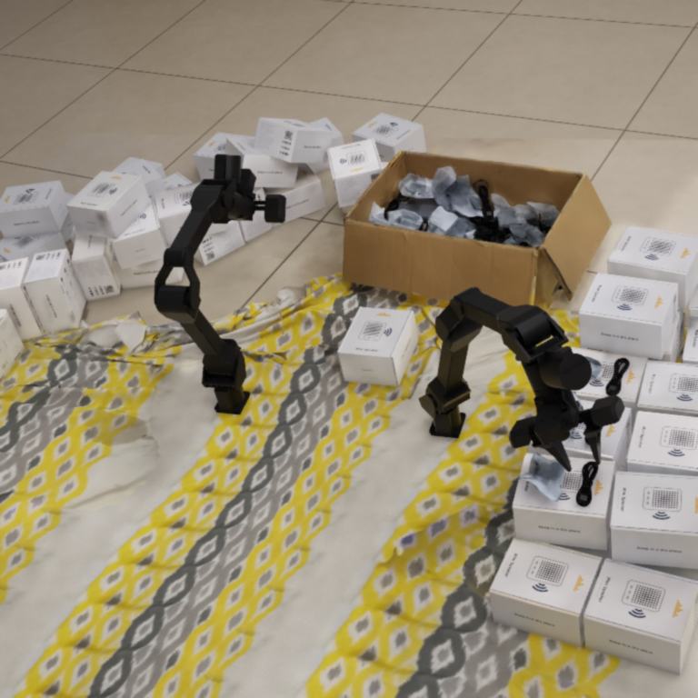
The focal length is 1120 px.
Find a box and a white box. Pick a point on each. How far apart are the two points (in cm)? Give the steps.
Box: at (626, 330), depth ≈ 211.4 cm
White box: at (51, 211), depth ≈ 299.7 cm
Offset across the image ≈ 136.8 cm
Depth offset = 299.7 - 211.4 = 88.3 cm
Straight-line distance = √(offset across the image² + depth offset²) = √(136.8² + 88.3²) = 162.8 cm
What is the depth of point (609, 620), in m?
1.815
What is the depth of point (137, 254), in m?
2.833
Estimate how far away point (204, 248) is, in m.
2.918
